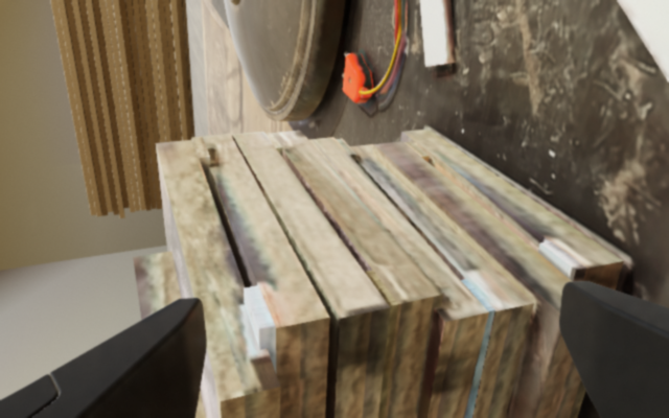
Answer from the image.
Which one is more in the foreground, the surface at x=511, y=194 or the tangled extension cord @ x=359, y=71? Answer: the surface at x=511, y=194
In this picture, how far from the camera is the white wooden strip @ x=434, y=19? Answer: 37.9 centimeters
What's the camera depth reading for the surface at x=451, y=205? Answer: 31.3 centimeters
